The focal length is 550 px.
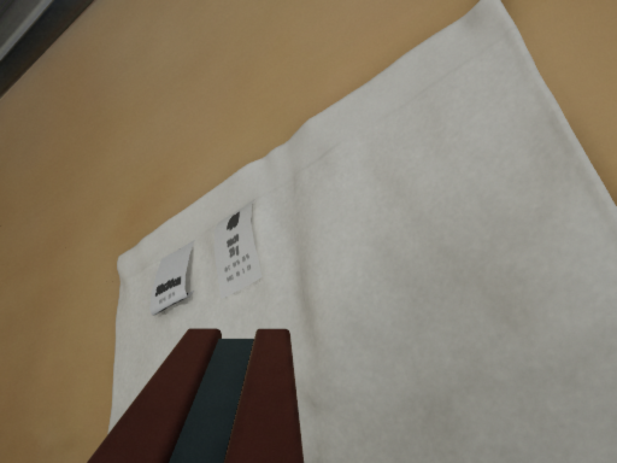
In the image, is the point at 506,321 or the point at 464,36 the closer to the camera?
the point at 506,321

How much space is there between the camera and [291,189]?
0.30 m

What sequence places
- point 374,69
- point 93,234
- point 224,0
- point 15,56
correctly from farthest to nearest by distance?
point 15,56
point 93,234
point 224,0
point 374,69

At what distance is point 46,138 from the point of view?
58.9 cm

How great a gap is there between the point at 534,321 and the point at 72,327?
1.145ft

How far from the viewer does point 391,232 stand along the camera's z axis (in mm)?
240

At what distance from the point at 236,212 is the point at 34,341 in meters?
0.25

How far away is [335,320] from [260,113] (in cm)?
15.4

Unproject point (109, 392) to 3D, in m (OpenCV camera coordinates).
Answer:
(-0.130, 0.105, 0.357)

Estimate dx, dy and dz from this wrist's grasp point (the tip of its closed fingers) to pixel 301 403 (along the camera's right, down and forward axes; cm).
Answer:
(0.6, 5.4, 17.6)

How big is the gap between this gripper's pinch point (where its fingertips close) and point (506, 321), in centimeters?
14.8

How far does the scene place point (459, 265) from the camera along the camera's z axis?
212 millimetres

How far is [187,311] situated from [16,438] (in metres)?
0.22

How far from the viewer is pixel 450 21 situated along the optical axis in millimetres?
259

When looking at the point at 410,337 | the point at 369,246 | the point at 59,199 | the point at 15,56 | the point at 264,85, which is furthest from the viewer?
the point at 15,56

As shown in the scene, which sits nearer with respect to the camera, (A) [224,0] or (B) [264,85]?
(B) [264,85]

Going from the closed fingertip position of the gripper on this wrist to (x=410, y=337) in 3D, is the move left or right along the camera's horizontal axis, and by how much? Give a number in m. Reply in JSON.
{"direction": "right", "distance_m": 0.049}

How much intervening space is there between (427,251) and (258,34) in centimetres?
21.7

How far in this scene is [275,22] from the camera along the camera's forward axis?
35.8cm

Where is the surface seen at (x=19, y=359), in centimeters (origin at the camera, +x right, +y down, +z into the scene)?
(-24.5, 10.9, 46.4)

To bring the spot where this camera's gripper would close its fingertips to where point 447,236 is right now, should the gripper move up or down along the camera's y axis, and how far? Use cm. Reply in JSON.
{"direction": "up", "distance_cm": 2.1}

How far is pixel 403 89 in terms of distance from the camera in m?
0.26

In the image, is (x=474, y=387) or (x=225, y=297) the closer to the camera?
(x=474, y=387)

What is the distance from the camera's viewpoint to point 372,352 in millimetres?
225

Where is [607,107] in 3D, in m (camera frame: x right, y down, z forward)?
(0.107, -0.044, 0.197)

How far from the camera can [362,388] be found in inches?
8.76
